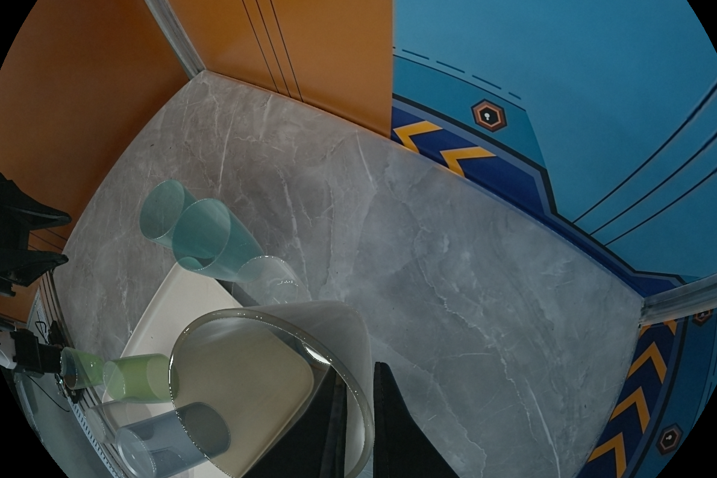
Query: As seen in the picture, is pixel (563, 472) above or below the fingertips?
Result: below
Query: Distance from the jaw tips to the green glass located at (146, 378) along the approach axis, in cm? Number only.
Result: 6.6
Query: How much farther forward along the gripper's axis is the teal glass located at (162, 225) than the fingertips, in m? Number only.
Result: 0.199
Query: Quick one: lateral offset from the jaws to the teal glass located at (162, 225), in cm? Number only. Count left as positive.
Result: 27.6
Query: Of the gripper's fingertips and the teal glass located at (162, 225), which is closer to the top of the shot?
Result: the teal glass located at (162, 225)
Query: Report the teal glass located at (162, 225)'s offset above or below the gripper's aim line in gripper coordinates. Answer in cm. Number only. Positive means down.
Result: 1.7
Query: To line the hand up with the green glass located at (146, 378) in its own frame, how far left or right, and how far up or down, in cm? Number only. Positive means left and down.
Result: 27.3, 17.4
